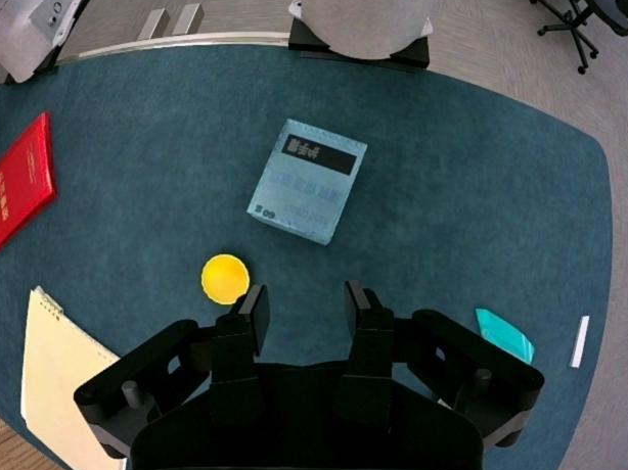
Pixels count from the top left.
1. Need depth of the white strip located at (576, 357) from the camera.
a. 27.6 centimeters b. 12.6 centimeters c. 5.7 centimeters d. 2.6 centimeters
a
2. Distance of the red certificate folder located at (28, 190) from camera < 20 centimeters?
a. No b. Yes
a
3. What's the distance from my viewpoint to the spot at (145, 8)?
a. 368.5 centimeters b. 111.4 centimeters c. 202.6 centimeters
b
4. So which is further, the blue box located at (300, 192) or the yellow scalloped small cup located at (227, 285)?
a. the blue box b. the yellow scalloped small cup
b
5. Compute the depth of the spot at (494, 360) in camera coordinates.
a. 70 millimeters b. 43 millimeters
a
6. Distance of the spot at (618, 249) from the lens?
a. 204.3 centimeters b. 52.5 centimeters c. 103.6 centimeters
c
